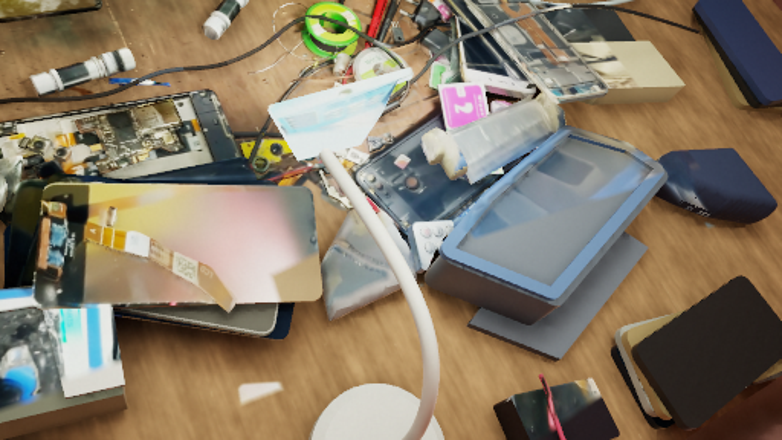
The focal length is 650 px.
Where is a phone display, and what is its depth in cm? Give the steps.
Location: (141, 249)
Edge pixels: (36, 246), (318, 249)
Apparent span = sqrt((318 - 36)^2 + (249 - 246)^2) = 282 px
Physical span ≈ 16.4 cm
Depth = focal length * physical span / apparent span = 650 * 16.4 / 282 = 37.8 cm
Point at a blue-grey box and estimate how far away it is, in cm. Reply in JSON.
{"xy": [570, 202], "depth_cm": 50.1}
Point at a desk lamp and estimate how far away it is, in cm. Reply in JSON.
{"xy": [347, 109], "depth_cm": 38.0}
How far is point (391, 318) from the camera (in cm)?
46.9
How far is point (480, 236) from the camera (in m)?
0.463
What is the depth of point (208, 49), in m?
0.532
